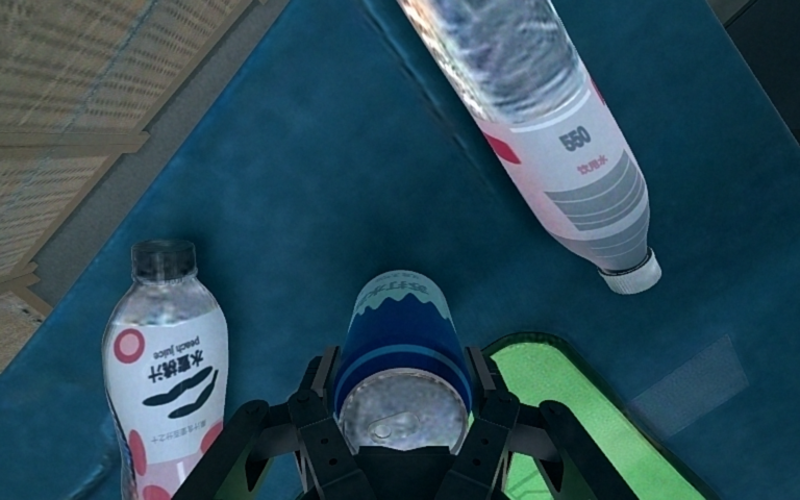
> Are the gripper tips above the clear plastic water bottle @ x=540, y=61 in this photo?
No
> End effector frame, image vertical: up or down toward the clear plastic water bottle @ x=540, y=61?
Up
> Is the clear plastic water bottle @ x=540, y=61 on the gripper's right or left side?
Right
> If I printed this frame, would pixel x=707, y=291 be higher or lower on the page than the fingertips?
Higher
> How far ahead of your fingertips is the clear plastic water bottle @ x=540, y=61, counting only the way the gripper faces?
Approx. 15 millimeters
